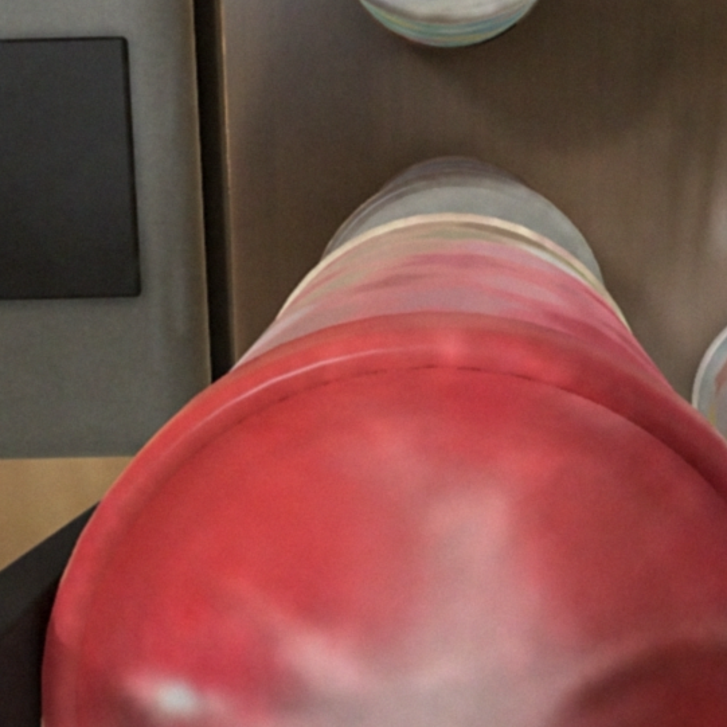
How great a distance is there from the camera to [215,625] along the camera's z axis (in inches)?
3.53

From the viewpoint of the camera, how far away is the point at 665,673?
8.7cm

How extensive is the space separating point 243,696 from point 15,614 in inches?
0.71

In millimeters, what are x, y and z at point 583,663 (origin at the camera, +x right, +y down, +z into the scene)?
(17, 22, 87)

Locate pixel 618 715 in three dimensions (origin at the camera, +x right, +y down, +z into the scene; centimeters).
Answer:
(2.0, 2.7, 8.8)

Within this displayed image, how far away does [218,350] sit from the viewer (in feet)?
3.253

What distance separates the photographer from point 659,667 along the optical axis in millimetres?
87

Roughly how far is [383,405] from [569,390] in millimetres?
14

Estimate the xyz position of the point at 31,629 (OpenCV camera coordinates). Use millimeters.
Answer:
(-25, 20, 90)

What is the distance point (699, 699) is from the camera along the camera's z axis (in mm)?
88

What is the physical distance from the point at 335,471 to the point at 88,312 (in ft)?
2.755

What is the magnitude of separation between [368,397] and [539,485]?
0.047 ft

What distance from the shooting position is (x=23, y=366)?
911 mm

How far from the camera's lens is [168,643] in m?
0.091

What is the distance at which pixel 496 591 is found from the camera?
0.086m

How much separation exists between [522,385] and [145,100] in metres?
0.823

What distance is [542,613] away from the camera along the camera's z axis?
8.6 cm
